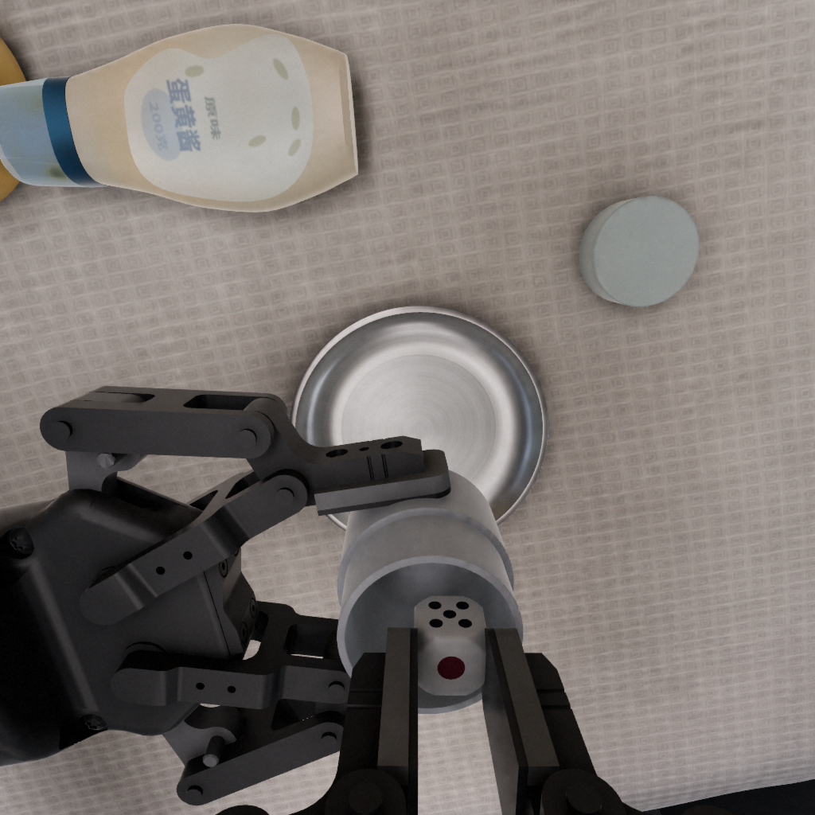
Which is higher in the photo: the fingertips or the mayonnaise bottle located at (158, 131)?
the mayonnaise bottle located at (158, 131)
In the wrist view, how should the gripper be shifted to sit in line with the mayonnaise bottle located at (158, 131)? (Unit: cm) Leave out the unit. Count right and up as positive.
[-11.1, 13.7]
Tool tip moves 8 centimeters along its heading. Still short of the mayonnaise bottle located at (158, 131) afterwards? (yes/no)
yes
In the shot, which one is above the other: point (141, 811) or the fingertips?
the fingertips
